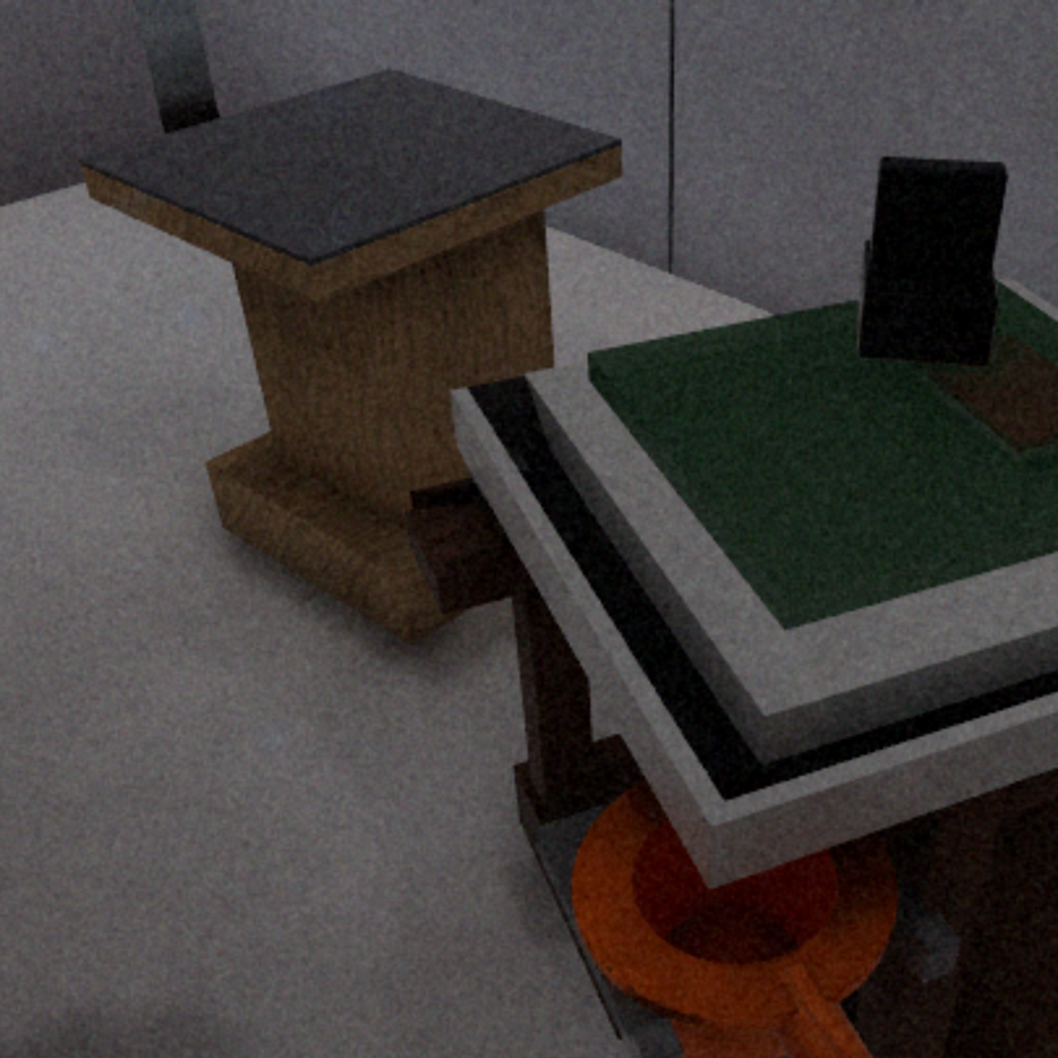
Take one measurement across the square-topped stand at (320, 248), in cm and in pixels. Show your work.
True size: about 17.1 cm
Edge pixels: (222, 527), (384, 70)
Size in pixels = sqrt((384 - 222)^2 + (527 - 70)^2) = 485 px
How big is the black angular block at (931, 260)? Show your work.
True size: about 4.1 cm
Edge pixels: (923, 363), (939, 159)
Size in pixels = sqrt((939 - 923)^2 + (363 - 159)^2) = 205 px
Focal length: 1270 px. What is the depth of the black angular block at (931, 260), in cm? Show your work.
Distance = focal length * true size / size in pixels = 1270 * 4.1 / 205 = 25.4 cm
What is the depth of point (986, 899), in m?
0.318
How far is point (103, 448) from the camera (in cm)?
51.9
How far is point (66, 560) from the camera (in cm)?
46.1
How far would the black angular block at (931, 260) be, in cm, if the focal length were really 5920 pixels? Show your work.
Distance = focal length * true size / size in pixels = 5920 * 4.1 / 205 = 118.4 cm
